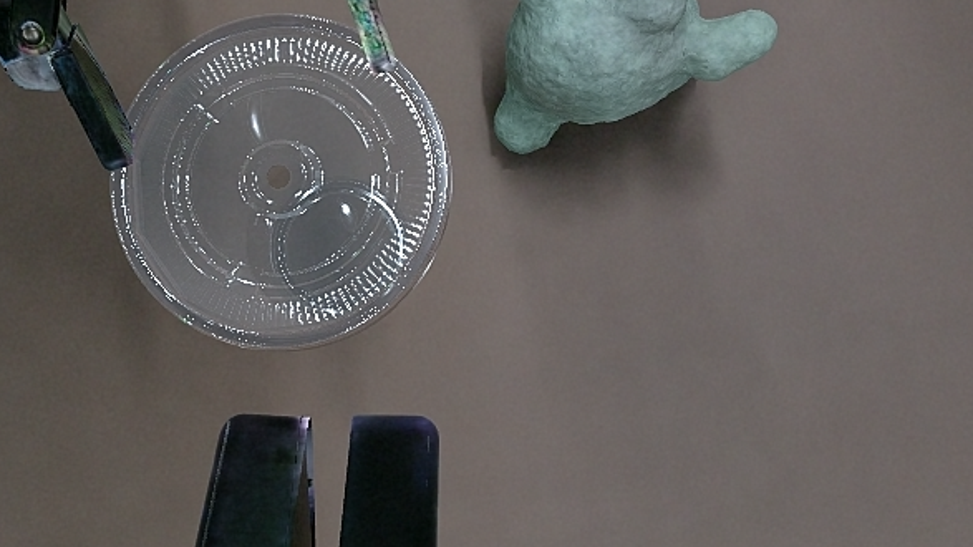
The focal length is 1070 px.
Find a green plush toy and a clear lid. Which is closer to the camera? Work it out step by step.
Green plush toy: pixel (617, 9), depth ≈ 37.8 cm
Clear lid: pixel (196, 262), depth ≈ 31.1 cm
Compare the depths: 31.1 < 37.8
Closer to the camera: clear lid
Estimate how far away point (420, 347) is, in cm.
44.9
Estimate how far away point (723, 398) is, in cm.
44.0
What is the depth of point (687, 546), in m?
0.432
